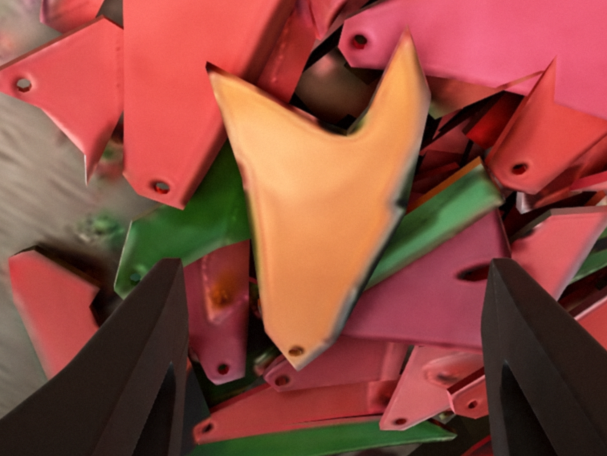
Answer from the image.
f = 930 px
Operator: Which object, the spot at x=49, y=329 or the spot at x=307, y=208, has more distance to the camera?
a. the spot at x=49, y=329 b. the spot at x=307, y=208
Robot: a. the spot at x=49, y=329
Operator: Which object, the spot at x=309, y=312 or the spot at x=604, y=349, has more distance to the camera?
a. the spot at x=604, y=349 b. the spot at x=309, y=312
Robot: b. the spot at x=309, y=312
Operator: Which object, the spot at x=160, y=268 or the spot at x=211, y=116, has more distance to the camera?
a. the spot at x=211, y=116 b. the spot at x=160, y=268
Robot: a. the spot at x=211, y=116
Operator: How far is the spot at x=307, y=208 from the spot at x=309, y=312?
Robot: 1.1 inches
